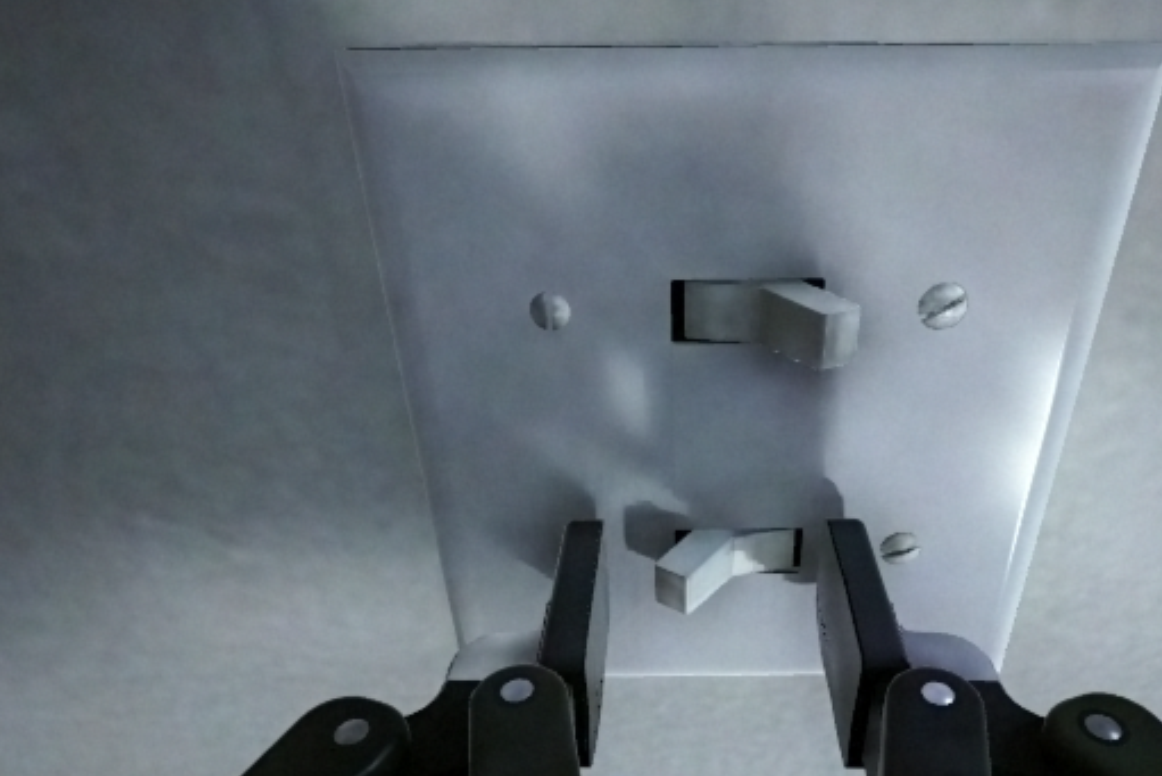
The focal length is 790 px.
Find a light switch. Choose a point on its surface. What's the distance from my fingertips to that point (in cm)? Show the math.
Where the fingertips would meet: pixel (714, 562), depth ~ 14.4 cm
Light switch: pixel (781, 324), depth ~ 11.7 cm
Forward = object depth - fingertip depth = 11.7 - 14.4 = -2.7 cm
Right of the fingertips ~ 0.9 cm
Down from the fingertips ~ -3.7 cm
Straight-line distance = sqrt(forward**2 + right**2 + down**2) = sqrt((-2.7)**2 + 0.9**2 + (-3.7)**2) = 4.7 cm
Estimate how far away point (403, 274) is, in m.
0.119
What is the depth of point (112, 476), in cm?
14.4
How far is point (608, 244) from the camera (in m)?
0.117
